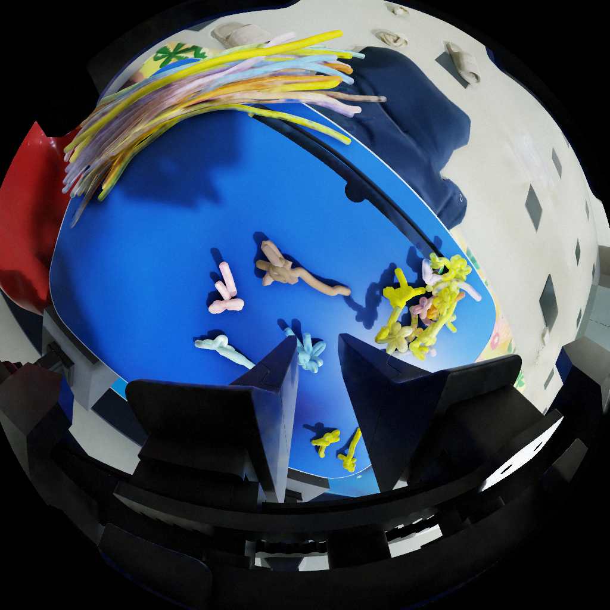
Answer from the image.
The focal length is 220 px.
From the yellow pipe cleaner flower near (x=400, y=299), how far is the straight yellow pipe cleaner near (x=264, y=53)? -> approx. 26.9 cm
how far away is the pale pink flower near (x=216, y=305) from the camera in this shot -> approx. 20.0 cm
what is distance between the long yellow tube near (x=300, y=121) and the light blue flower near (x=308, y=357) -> approx. 22.8 cm
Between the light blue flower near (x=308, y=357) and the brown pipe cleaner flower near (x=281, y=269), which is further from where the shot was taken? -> the light blue flower
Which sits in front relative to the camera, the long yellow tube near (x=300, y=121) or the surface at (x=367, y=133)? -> the long yellow tube near (x=300, y=121)
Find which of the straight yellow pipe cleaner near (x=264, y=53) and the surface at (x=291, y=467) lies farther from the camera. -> the surface at (x=291, y=467)
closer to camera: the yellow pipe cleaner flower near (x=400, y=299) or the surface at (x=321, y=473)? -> the yellow pipe cleaner flower near (x=400, y=299)
